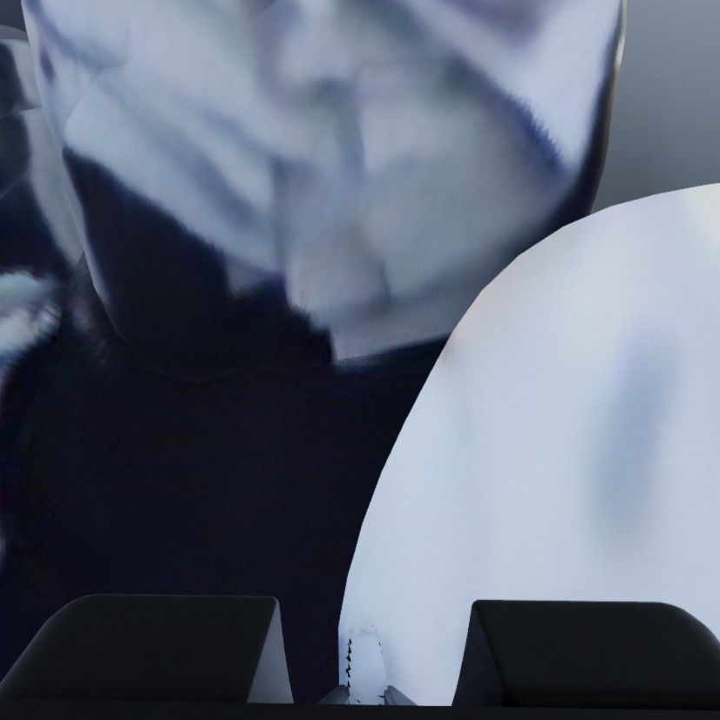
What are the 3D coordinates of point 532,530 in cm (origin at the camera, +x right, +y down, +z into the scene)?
(5.1, 5.0, 15.9)

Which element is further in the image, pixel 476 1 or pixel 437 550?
pixel 476 1

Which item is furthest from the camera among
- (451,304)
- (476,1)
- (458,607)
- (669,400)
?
(476,1)

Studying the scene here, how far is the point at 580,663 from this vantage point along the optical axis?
41mm

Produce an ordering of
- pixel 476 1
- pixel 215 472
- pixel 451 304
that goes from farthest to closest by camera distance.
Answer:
pixel 476 1
pixel 451 304
pixel 215 472

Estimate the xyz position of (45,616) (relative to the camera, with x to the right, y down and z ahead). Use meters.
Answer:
(-0.165, 0.135, 0.279)

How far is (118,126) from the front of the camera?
34.5cm

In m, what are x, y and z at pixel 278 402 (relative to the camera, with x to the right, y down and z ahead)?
(-0.049, 0.026, 0.323)

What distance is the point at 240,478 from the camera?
30.4 cm

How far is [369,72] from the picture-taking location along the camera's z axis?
353 millimetres

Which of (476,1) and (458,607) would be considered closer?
(458,607)

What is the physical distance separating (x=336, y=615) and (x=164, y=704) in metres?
0.256

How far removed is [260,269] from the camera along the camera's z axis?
32.5 cm

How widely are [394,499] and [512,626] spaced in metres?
0.117

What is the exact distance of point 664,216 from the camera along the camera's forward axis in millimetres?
203

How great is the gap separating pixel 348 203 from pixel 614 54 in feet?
0.725

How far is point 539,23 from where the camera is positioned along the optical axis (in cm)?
35.3

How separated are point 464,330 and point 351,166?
7.59 inches

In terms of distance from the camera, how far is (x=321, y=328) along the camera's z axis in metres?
0.320

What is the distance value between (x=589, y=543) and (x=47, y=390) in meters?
0.312

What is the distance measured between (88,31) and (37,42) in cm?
4.7

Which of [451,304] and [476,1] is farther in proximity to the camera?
[476,1]

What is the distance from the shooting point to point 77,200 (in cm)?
34.2
